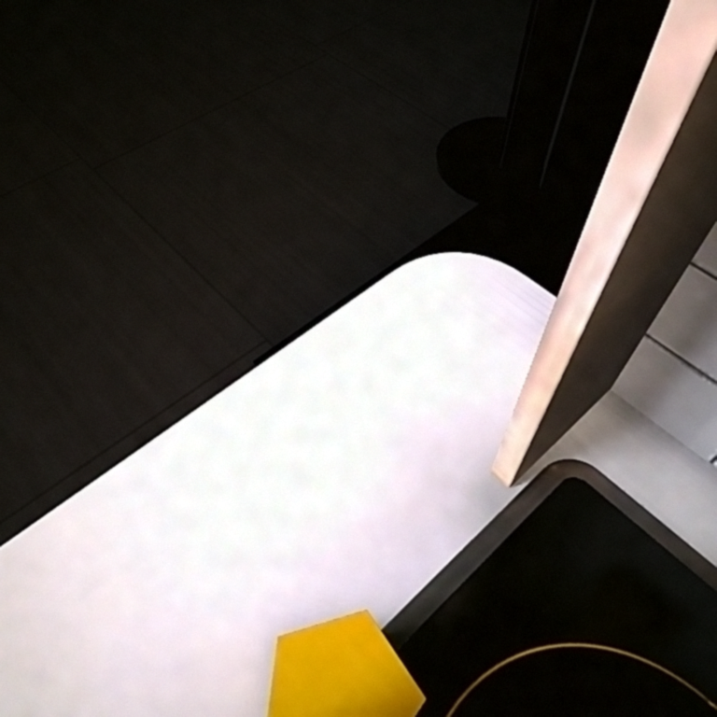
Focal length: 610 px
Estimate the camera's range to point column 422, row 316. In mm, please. 275
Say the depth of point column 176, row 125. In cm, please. 126.5
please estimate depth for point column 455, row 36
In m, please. 1.452
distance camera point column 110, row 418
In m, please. 0.879
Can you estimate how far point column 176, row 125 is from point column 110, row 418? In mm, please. 686
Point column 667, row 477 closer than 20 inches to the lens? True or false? true
